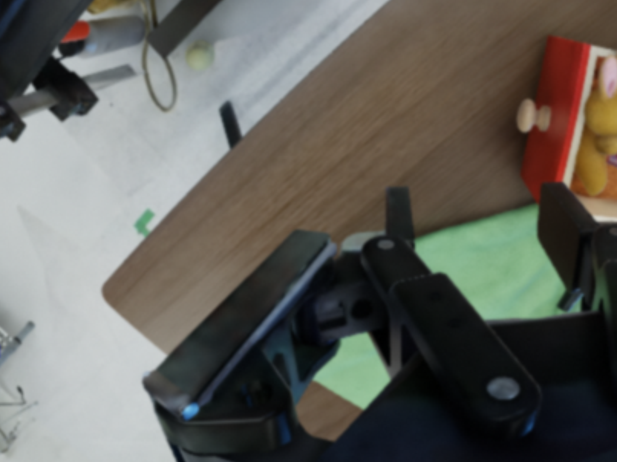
**Say the depth of the spot at (x=574, y=393). Roughly is fine.**
roughly 0.07 metres

**Say the depth of the spot at (x=516, y=80). Roughly is fine.**
roughly 0.35 metres

**Say the depth of the spot at (x=510, y=72). Roughly is fine.**
roughly 0.34 metres

**Say the depth of the spot at (x=57, y=129). Roughly is fine.**
roughly 1.17 metres

**Say the depth of the spot at (x=62, y=325). Roughly is fine.**
roughly 1.45 metres

**Say the depth of the spot at (x=550, y=205). Roughly is fine.**
roughly 0.15 metres

